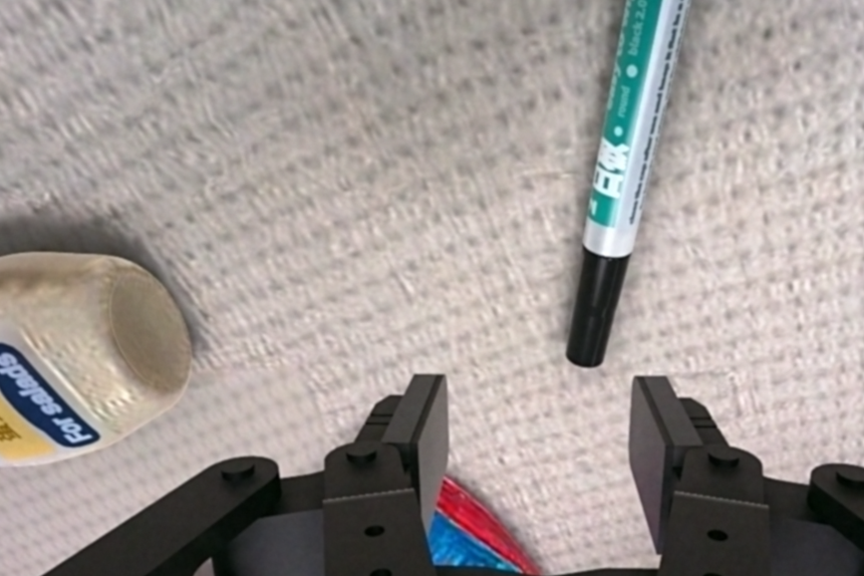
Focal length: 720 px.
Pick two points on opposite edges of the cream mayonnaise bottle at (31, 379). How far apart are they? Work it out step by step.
Physical size ≈ 7.4 cm
Opposite edges: (23, 253), (37, 465)
Size in pixels = √((37 − 23)² + (465 − 253)²) = 212 px
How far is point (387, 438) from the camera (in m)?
0.125
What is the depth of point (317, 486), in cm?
11.7
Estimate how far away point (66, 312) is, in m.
0.216
